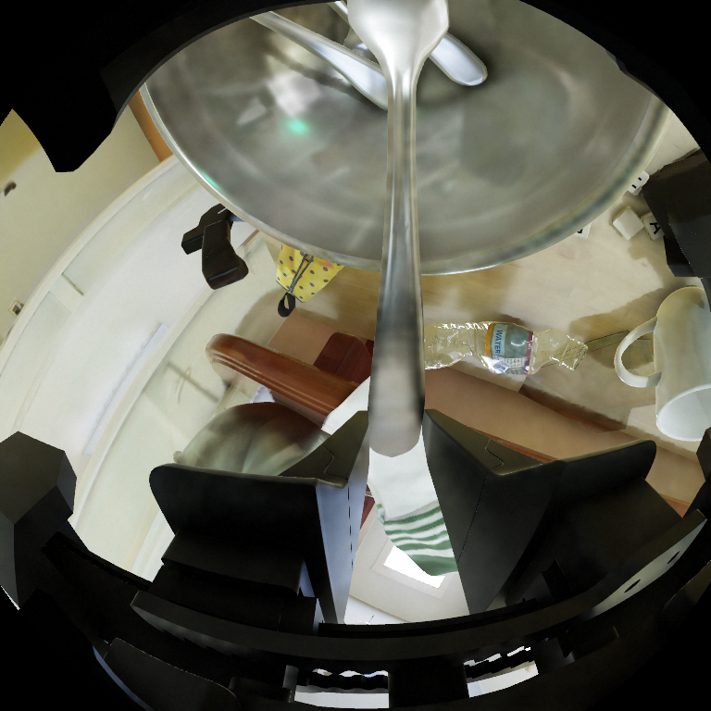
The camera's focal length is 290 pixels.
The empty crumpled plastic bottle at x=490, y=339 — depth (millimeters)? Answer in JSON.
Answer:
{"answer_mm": 245}
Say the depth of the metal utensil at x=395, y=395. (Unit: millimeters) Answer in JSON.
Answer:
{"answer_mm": 101}
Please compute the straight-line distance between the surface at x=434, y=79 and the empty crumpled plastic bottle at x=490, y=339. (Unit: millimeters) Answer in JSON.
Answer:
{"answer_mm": 214}
